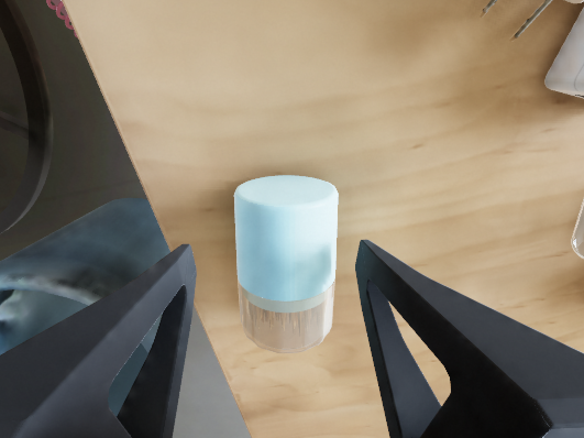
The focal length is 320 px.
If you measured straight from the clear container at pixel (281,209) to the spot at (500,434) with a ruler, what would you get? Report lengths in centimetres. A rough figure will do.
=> 8 cm
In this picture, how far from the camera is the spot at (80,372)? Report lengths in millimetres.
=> 49 mm
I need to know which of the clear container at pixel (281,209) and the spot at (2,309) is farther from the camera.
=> The spot at (2,309)
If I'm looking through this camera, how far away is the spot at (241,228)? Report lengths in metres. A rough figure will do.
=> 0.12 m
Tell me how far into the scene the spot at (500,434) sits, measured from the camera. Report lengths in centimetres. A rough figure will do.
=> 5 cm
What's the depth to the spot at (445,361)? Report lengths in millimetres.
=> 62 mm
